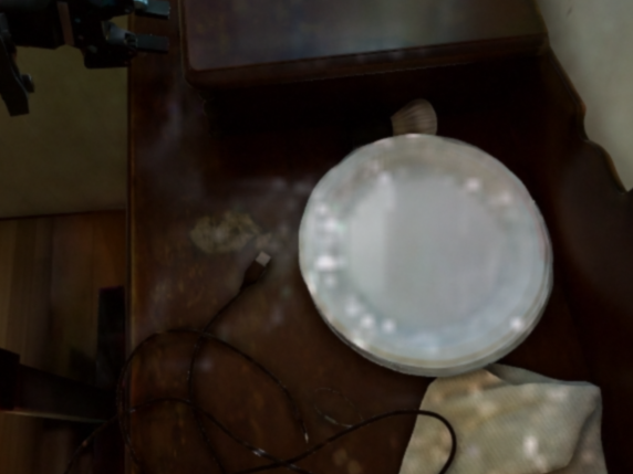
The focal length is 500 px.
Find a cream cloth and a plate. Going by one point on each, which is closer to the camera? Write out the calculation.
Cream cloth: pixel (546, 431), depth ≈ 43.6 cm
Plate: pixel (394, 286), depth ≈ 51.4 cm
Comparison: 43.6 < 51.4
Closer to the camera: cream cloth
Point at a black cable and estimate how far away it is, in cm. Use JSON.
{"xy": [262, 257], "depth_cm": 54.2}
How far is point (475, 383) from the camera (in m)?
0.480
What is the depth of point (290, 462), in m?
0.415
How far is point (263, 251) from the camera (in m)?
0.556
